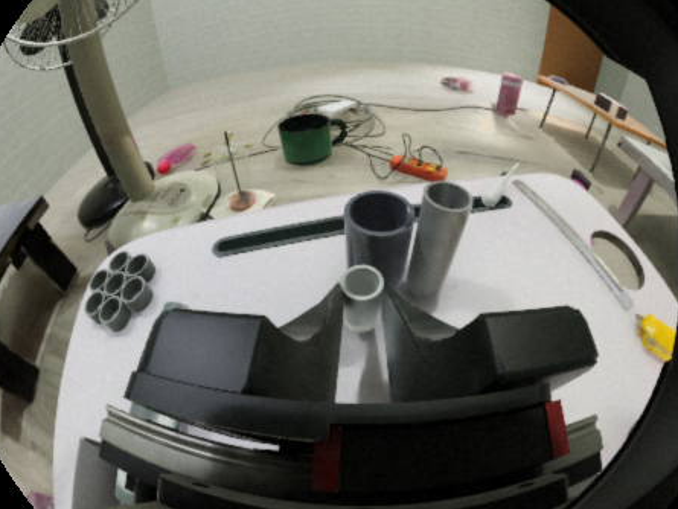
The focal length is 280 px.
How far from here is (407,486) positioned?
0.85 inches

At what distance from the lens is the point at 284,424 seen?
26mm

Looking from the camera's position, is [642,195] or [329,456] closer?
[329,456]

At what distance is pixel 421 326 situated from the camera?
79mm

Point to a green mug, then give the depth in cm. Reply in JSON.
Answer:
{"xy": [296, 140], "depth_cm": 72.5}

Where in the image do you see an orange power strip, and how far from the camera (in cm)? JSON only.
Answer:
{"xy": [424, 169], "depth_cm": 70.8}

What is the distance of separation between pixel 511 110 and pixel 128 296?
5.297ft

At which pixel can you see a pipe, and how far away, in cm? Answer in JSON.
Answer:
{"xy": [360, 293], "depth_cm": 16.2}

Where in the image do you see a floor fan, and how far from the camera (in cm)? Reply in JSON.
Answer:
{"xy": [162, 208], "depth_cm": 60.4}

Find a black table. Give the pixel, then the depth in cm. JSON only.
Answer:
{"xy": [54, 268], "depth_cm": 47.4}

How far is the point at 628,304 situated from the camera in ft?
0.497

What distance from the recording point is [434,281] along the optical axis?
16.7 centimetres

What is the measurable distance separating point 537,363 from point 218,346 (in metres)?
0.041

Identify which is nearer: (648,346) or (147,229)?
(648,346)

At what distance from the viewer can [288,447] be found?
0.064 meters

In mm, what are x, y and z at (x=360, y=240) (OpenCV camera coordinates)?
(12, -8, 151)

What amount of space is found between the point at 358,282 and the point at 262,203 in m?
0.584

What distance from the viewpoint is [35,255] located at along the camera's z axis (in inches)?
16.18

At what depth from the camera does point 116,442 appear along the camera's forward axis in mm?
27

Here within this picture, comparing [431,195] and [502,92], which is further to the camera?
[502,92]

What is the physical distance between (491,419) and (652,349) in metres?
0.267

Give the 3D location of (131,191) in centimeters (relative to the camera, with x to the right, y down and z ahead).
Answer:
(-56.0, -16.8, 59.9)

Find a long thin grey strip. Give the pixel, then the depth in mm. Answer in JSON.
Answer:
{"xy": [620, 293], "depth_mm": 160}
